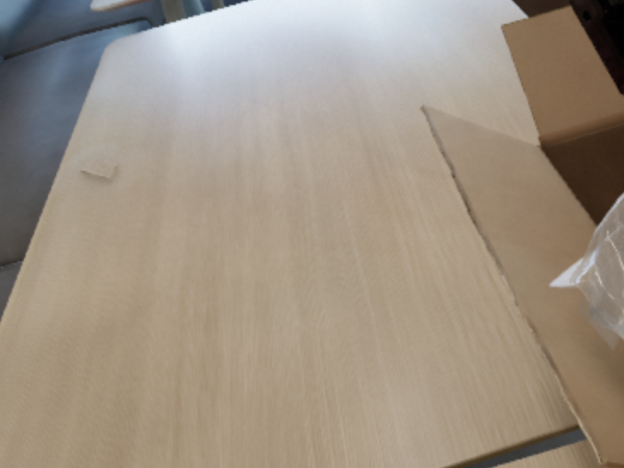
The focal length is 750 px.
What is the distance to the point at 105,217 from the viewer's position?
49.30 inches

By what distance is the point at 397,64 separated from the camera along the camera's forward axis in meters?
1.40

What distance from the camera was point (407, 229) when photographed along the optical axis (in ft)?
3.22

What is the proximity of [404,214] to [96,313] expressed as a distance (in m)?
0.42

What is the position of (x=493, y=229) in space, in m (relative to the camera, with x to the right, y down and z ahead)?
(0.102, -0.002, 0.414)

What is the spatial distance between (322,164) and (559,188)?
700 millimetres

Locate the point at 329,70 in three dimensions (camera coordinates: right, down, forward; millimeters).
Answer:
(36, -315, 1459)

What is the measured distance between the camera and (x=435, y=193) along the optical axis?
1.03 meters

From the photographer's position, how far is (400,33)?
150.8 cm

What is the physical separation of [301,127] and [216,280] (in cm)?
38.6

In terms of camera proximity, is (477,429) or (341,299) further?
(341,299)

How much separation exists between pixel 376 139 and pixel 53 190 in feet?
1.89

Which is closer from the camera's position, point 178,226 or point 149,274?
point 149,274

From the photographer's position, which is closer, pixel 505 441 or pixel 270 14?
pixel 505 441

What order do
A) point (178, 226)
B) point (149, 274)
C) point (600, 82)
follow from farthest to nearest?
point (178, 226), point (149, 274), point (600, 82)

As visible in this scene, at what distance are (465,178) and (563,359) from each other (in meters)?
0.16

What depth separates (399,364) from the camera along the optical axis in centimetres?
80.0

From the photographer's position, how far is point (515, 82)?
3.963 ft

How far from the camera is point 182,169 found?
1.31 m

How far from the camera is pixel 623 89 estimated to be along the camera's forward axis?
1.096ft

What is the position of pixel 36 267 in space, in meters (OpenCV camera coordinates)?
(-0.396, 0.048, 1.192)

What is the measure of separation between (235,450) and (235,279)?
0.28 metres

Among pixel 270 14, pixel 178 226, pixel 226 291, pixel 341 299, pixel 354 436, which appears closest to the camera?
pixel 354 436
